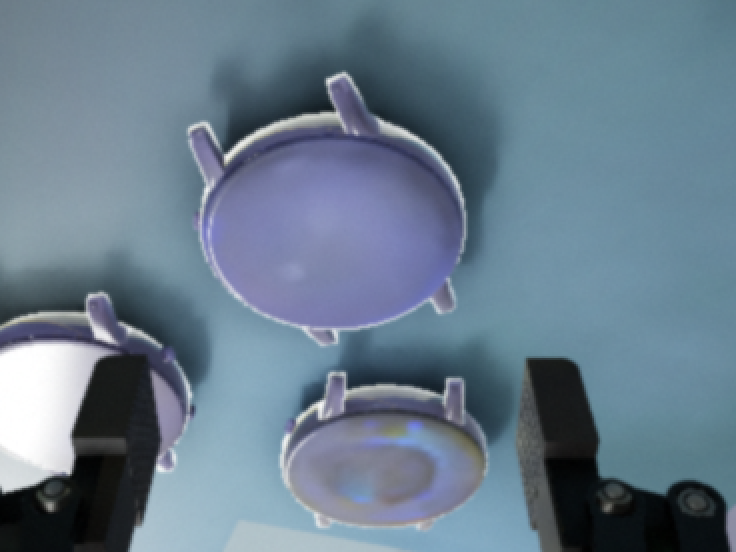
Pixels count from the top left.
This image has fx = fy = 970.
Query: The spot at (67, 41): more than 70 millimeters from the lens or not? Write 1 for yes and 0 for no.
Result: 1
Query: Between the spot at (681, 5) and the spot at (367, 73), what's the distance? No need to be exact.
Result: 5 centimeters
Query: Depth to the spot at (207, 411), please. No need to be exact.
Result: Somewhere near 23 centimeters.
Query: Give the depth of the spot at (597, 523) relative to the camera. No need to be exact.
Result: Depth: 12 centimeters.
